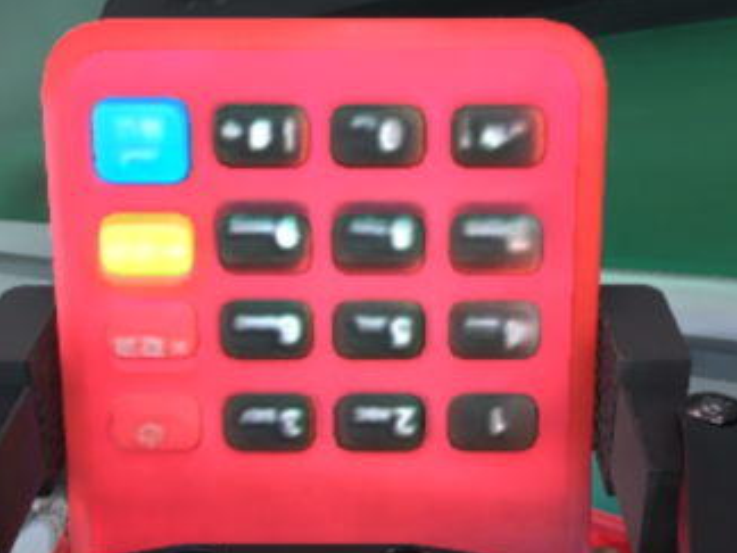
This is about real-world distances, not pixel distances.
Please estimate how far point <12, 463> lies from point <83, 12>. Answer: 49.6 cm
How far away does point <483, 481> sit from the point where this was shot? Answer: 13.0 cm
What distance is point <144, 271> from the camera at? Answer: 12.6 cm
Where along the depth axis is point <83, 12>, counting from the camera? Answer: 57.4 cm
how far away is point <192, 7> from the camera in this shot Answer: 42.8 cm
